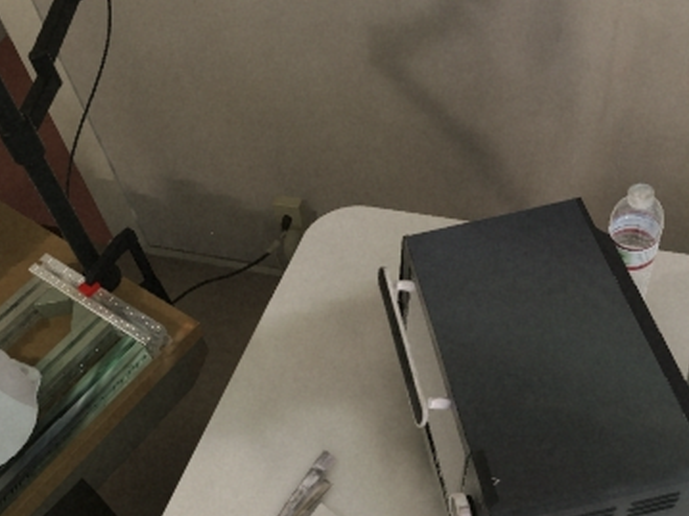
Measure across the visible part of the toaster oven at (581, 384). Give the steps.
Real size ≈ 26.3 cm
Endpoints: (416, 424), (675, 362)
Size in pixels = √((675 - 416)² + (424 - 362)²) = 266 px
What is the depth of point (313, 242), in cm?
124.8
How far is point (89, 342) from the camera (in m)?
1.144
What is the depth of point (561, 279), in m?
0.883
